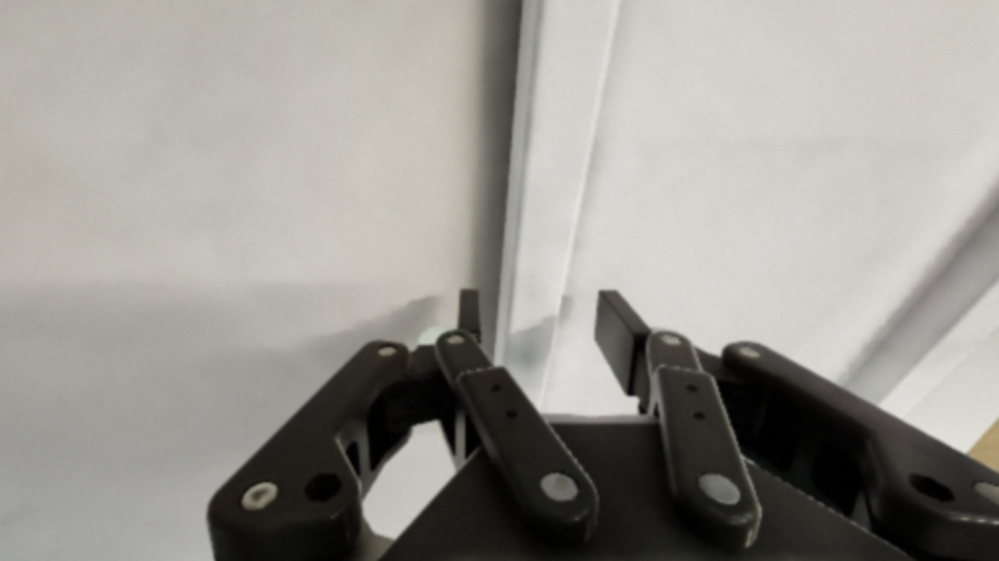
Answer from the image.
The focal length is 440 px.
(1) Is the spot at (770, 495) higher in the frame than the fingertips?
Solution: no
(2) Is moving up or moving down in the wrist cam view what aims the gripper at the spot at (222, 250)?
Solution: up
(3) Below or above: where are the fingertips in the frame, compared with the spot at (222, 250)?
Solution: below
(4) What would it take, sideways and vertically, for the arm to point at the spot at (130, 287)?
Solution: left: 16.6 cm / up: 0.6 cm
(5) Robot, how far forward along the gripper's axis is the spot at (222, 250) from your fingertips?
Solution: 0.8 cm
